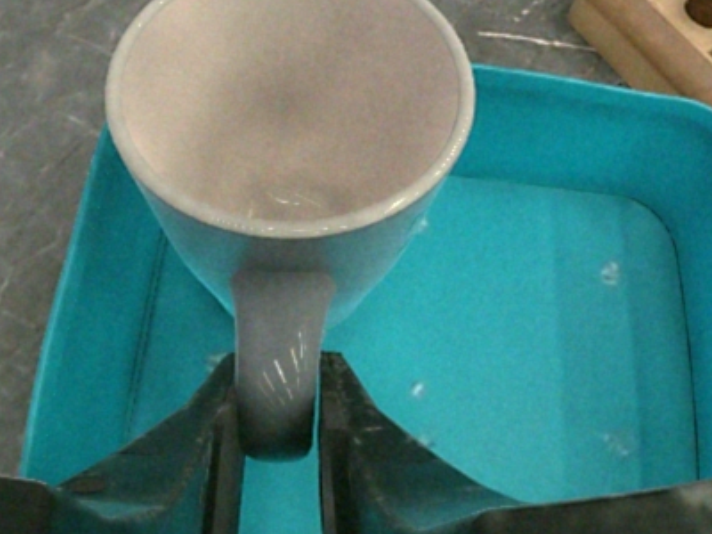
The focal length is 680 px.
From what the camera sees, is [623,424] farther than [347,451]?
Yes

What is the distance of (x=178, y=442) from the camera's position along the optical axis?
0.300 feet

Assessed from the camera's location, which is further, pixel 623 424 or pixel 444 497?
pixel 623 424

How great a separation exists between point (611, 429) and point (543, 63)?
145 millimetres

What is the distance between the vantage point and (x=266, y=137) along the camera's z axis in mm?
185

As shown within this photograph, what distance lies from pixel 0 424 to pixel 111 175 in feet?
0.28

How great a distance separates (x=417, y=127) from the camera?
153 mm

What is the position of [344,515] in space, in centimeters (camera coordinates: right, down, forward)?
(-0.1, 3.4, 8.9)

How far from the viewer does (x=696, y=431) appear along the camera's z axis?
198 millimetres

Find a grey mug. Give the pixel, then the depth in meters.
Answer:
(326, 82), 0.168 meters

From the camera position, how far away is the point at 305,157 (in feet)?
0.63

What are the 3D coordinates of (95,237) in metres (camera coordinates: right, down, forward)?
(-0.064, -0.007, 0.159)

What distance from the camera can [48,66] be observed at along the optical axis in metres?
0.23

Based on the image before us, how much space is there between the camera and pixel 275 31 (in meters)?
0.15

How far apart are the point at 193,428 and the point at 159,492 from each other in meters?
0.03

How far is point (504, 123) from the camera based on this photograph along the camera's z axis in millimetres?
201

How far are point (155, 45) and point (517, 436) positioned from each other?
14.5 centimetres

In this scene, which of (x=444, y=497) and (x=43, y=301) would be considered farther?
(x=43, y=301)
